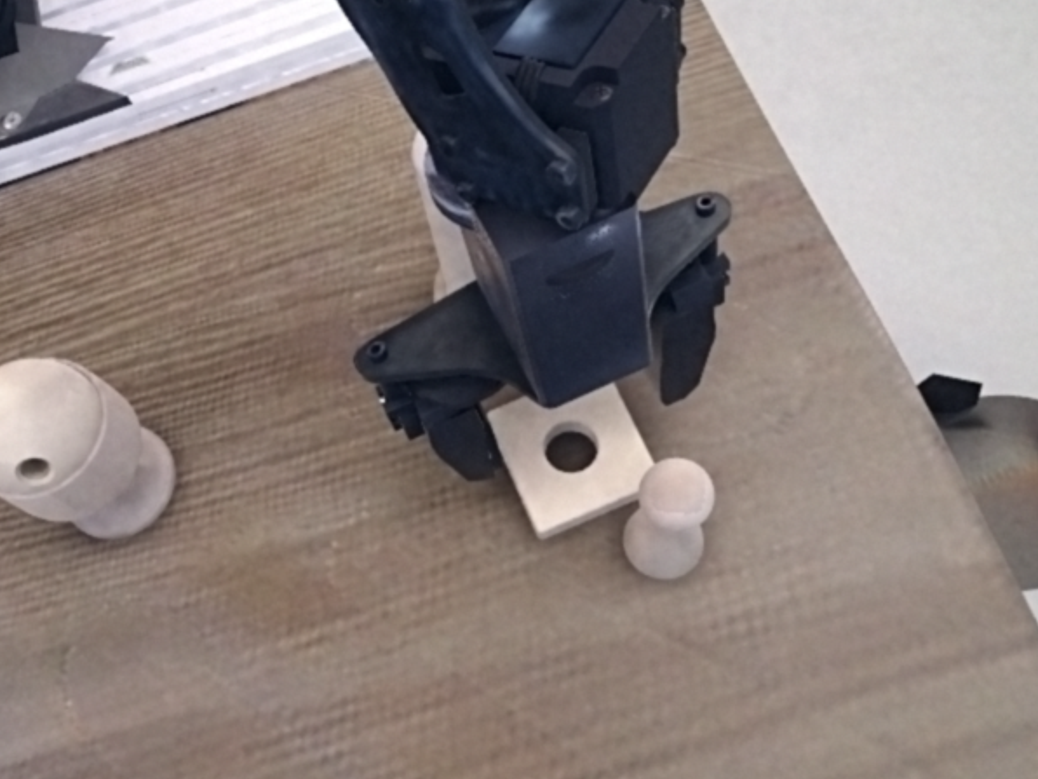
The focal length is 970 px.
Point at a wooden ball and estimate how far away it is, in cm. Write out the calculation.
Position in the image: (13, 450)
Edge pixels: (30, 359), (30, 492)
Span in the image = 492 - 359 = 133 px
Actual span ≈ 4.0 cm
Distance = focal length × actual span / span in the image = 970 × 4.0 / 133 = 29.2 cm
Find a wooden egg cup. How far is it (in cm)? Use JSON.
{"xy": [136, 497], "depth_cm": 33.8}
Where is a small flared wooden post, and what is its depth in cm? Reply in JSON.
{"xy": [660, 514], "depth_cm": 25.6}
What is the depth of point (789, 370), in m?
0.322
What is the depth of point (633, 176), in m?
0.186
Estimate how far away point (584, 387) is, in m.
0.226
